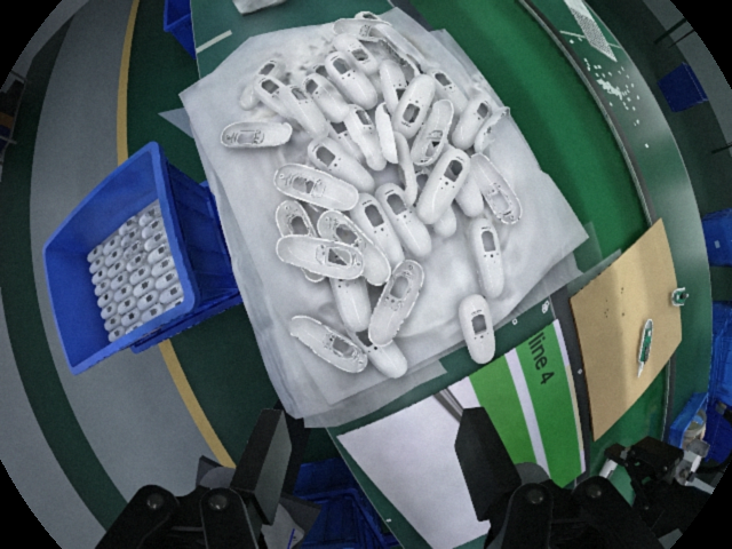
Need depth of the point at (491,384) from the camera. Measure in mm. I'd say 331mm.
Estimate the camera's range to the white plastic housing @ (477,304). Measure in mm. 296mm.
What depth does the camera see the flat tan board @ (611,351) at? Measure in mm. That's 337mm.
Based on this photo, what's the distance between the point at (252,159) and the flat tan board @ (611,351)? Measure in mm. ~626mm
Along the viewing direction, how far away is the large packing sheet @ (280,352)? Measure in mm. 325mm, roughly.
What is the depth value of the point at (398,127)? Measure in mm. Depth: 304mm.
